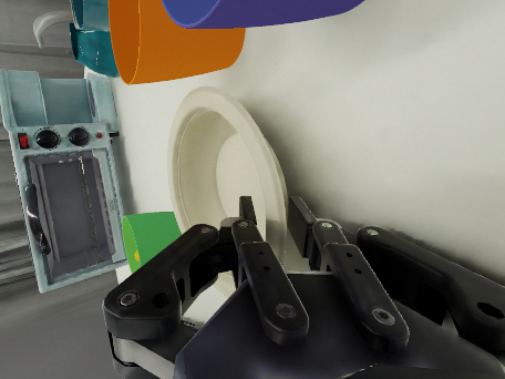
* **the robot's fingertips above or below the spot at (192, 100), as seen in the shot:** Below.
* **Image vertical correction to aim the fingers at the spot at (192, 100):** Up.
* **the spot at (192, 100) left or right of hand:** Left.
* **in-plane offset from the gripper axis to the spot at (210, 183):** Left: 1.6 in, down: 0.5 in.
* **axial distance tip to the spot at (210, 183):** 3.4 in.
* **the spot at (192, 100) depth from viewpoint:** 7.5 in.
